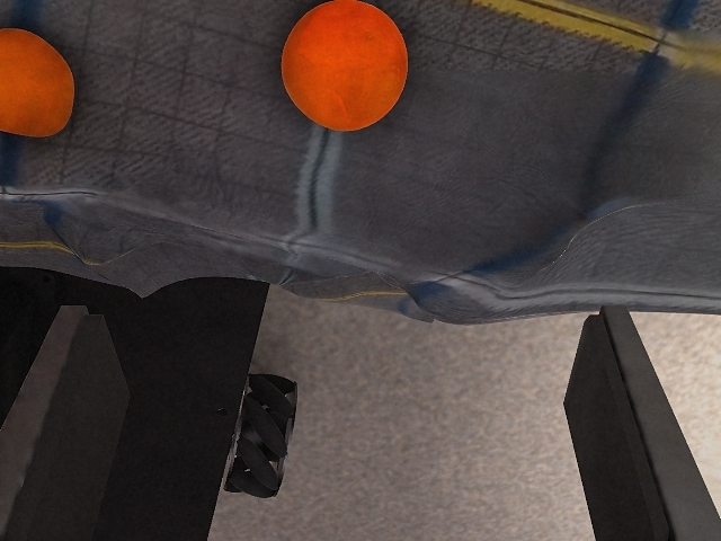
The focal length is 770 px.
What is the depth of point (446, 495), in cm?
124.3
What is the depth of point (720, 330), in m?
1.099
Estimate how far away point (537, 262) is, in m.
0.308
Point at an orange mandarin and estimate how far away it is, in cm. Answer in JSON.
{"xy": [322, 76], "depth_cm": 23.9}
